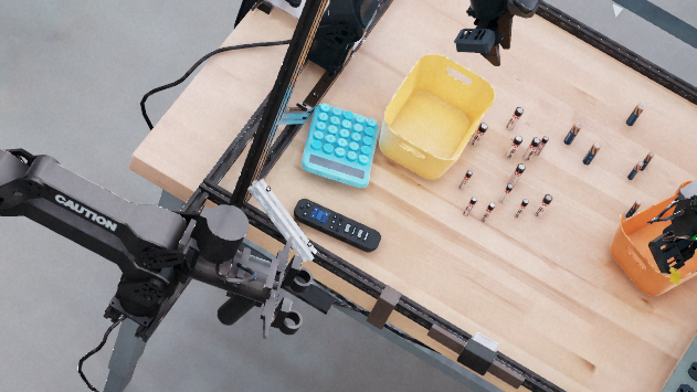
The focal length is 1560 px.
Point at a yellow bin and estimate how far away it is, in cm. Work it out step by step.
Location: (443, 120)
Endpoints: (395, 92), (470, 138)
Apparent span = sqrt((470 - 395)**2 + (138 - 92)**2) = 88 px
Real span ~ 14.8 cm
Distance from the camera = focal length * real span / apparent span = 1560 * 14.8 / 88 = 262.4 cm
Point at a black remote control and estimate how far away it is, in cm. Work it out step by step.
Location: (327, 224)
Endpoints: (295, 206), (378, 244)
Apparent span = sqrt((378 - 295)**2 + (244 - 206)**2) = 91 px
Real span ~ 14.3 cm
Distance from the camera = focal length * real span / apparent span = 1560 * 14.3 / 91 = 245.1 cm
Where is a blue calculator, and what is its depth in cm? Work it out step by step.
Location: (341, 141)
Endpoints: (307, 136), (373, 153)
Apparent span = sqrt((373 - 307)**2 + (153 - 136)**2) = 68 px
Real span ~ 11.1 cm
Distance from the camera = focal length * real span / apparent span = 1560 * 11.1 / 68 = 254.6 cm
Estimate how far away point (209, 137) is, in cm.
249.1
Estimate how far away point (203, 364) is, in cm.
323.5
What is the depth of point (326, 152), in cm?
250.7
